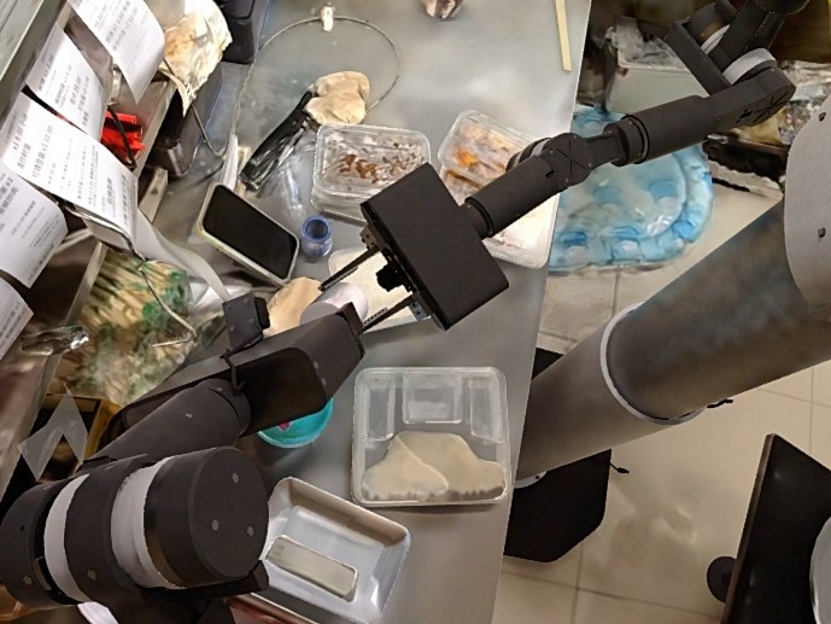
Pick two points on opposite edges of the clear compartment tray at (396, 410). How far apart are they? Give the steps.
Real span: about 20.4 cm
Edges: (353, 436), (508, 436)
Span in the image = 508 - 353 = 155 px
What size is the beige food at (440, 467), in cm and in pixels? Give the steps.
Real span: about 16.5 cm
Edges: (376, 464), (502, 470)
Span in the image = sqrt((502 - 376)^2 + (470 - 464)^2) = 126 px
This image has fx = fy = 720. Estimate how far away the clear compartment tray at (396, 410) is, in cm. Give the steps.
Distance = focal length * real span / span in the image = 720 * 20.4 / 155 = 94.8 cm
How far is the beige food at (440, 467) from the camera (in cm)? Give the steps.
Distance = focal length * real span / span in the image = 720 * 16.5 / 126 = 94.3 cm
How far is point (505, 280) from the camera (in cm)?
70.5
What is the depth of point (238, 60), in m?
1.086
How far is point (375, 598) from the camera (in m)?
0.822
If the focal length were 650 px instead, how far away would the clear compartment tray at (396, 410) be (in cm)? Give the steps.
Distance = focal length * real span / span in the image = 650 * 20.4 / 155 = 85.5 cm
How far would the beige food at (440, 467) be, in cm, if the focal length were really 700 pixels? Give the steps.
Distance = focal length * real span / span in the image = 700 * 16.5 / 126 = 91.7 cm
